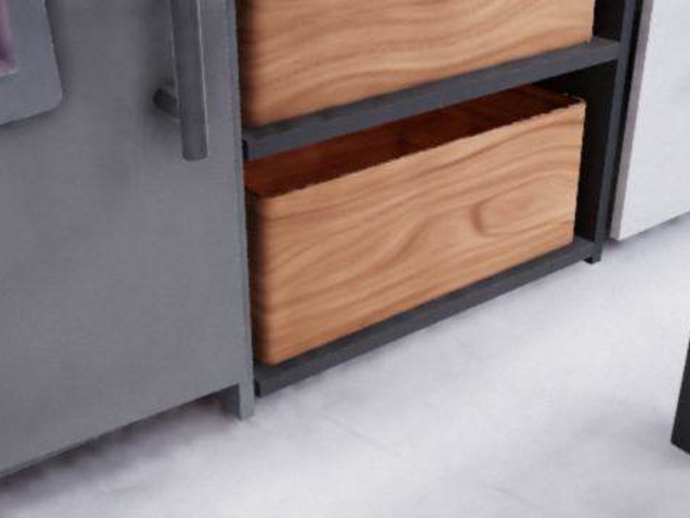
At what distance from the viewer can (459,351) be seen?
70.1cm

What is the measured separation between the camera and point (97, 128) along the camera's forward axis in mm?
490

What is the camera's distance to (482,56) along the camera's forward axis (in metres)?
0.665

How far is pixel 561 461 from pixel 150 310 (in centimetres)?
25.9

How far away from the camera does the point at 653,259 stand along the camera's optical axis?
32.43 inches

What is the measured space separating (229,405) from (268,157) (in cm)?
28.0

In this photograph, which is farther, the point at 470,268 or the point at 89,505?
the point at 470,268

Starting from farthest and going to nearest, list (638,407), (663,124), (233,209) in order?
1. (663,124)
2. (638,407)
3. (233,209)

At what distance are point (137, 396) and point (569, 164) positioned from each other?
38.1cm

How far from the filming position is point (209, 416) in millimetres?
633

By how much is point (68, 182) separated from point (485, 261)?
1.152 ft

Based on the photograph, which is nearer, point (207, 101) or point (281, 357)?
point (207, 101)

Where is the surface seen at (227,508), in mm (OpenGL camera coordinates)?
(-66, -141, -557)

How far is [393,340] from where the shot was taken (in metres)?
0.697

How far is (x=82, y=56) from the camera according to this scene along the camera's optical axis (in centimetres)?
47.1

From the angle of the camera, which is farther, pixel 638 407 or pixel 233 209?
pixel 638 407

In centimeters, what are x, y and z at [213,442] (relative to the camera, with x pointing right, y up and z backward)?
(-8.1, -11.3, -61.0)

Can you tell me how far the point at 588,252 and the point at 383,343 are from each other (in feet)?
0.705

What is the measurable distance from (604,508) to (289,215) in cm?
24.9

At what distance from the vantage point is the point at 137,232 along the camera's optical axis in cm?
52.6

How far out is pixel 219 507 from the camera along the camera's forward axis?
1.832 ft

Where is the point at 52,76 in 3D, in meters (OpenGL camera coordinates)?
(-0.135, 0.084, -0.453)

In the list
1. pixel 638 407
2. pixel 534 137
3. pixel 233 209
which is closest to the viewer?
pixel 233 209
